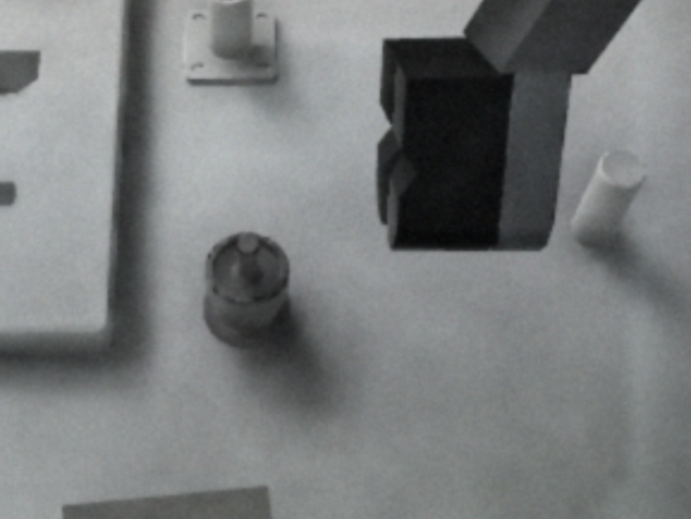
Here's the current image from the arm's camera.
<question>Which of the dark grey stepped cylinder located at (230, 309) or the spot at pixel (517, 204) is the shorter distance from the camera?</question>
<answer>the spot at pixel (517, 204)</answer>
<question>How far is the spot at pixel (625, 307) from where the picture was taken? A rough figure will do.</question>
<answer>8 inches</answer>
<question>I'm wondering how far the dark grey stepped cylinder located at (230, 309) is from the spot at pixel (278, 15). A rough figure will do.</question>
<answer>3 inches</answer>
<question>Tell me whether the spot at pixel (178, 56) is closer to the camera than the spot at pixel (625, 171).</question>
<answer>nope</answer>
